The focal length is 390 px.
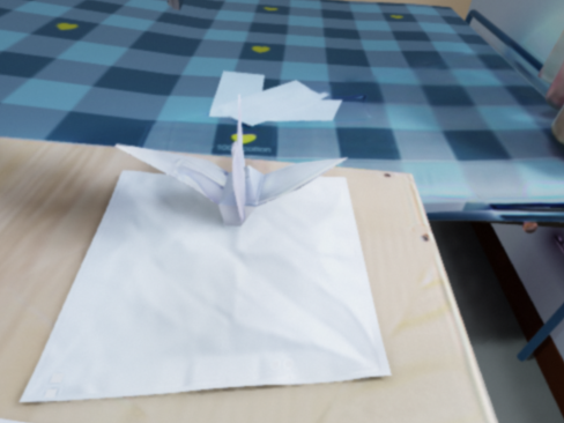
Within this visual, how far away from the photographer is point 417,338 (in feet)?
0.850

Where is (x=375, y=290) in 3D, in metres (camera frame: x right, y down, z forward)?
(0.078, 0.063, 0.292)

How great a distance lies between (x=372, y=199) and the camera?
38.0cm

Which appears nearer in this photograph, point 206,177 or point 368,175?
point 206,177

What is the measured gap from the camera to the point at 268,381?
0.766ft

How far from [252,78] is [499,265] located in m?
0.966

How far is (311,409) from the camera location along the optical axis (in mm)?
223

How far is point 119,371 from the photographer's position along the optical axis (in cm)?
24.3

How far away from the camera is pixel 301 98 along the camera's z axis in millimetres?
815

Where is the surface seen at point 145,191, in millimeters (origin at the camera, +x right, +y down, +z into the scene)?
(-112, -16, 371)

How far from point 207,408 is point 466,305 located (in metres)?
1.088

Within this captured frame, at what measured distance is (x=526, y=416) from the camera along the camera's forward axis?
2.753ft

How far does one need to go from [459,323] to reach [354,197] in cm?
16.2

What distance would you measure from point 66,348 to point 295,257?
15.8cm

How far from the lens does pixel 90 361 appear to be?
24.8cm

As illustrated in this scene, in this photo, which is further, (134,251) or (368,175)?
(368,175)
